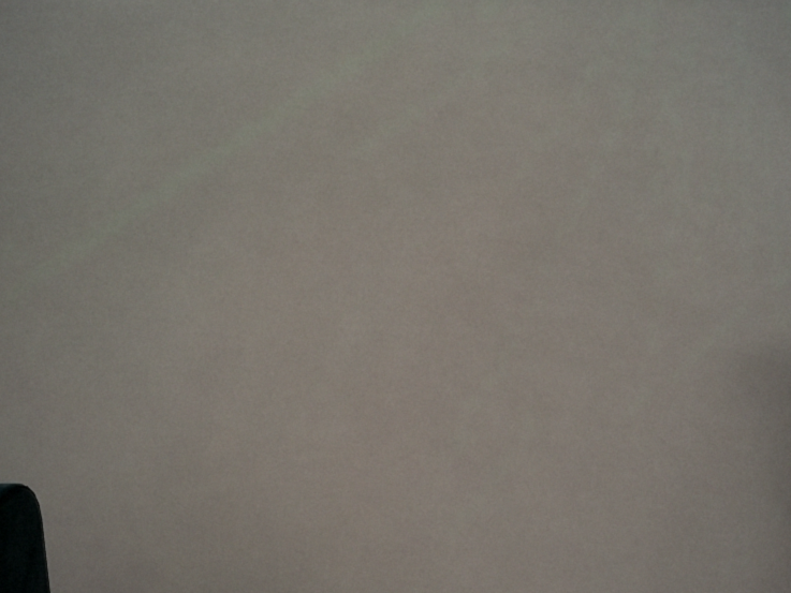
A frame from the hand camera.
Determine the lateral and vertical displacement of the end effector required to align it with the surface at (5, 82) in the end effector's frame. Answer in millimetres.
128 left, 28 up
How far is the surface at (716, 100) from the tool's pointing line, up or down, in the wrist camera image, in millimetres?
25 up
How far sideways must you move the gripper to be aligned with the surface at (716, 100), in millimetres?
65 right
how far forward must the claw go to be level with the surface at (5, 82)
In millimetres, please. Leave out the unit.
229
